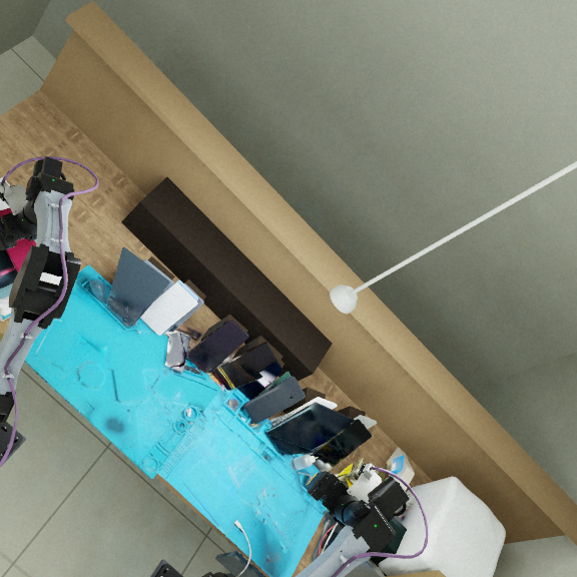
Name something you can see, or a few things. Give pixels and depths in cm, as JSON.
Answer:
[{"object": "glossy black panel", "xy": [348, 445], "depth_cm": 199.9}, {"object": "dark phone", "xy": [209, 351], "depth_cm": 190.9}, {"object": "blue silicone mat", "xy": [273, 529], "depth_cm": 189.4}]

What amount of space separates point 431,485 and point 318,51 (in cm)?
143.4

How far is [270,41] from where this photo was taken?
2592 mm

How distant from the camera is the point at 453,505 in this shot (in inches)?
78.12

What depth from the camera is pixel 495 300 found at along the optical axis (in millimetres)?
2846

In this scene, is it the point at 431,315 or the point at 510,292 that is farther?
the point at 431,315

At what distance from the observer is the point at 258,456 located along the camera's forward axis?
1.95 meters

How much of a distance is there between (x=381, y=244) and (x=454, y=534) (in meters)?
1.28

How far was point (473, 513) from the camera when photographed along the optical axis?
2017 mm

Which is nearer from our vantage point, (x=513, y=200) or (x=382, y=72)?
(x=513, y=200)

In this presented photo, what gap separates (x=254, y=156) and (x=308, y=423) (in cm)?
131.3

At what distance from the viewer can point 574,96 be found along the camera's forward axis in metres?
2.23

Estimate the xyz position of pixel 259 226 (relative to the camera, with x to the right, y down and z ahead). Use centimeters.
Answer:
(-7.2, -15.6, 192.4)

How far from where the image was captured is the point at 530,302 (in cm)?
277.6

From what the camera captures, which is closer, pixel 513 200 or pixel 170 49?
pixel 513 200

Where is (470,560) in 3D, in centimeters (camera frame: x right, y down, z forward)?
(46.9, 70.1, 194.8)

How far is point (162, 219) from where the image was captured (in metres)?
1.91

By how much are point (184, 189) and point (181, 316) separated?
0.34 metres
